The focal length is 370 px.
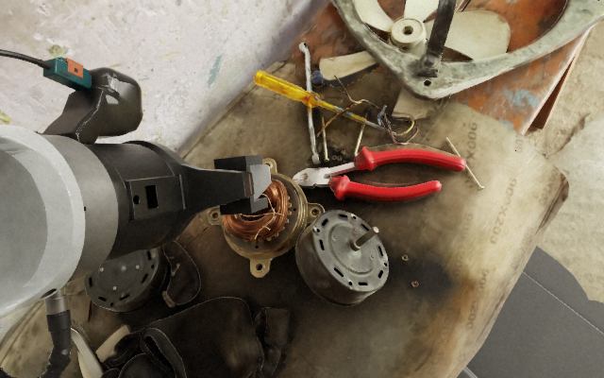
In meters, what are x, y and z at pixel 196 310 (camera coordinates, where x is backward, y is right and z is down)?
(-0.424, -0.120, 0.139)

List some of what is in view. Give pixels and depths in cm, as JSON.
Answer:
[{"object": "red handled pliers", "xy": [427, 157], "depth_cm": 41.5}, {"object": "yellow screwdriver", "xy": [314, 98], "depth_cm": 47.2}, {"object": "grey fan motor", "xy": [345, 267], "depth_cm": 34.6}]

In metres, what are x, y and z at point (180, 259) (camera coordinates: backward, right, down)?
(-0.453, -0.148, 0.086)

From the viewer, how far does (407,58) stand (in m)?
0.45

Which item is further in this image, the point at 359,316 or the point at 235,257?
the point at 235,257

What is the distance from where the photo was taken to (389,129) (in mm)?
446

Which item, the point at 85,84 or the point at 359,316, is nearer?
the point at 85,84

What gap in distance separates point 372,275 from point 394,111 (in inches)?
8.41

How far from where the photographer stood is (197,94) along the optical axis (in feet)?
1.71

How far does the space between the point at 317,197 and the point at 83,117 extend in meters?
0.29

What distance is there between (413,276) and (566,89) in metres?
0.81

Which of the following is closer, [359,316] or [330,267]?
[330,267]

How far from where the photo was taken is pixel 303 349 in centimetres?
39.6

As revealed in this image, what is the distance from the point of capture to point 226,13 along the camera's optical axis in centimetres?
48.9

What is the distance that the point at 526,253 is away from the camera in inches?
17.85

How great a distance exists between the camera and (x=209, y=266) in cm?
45.5

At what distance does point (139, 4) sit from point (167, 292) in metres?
0.32

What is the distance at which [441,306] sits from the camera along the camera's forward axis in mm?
400
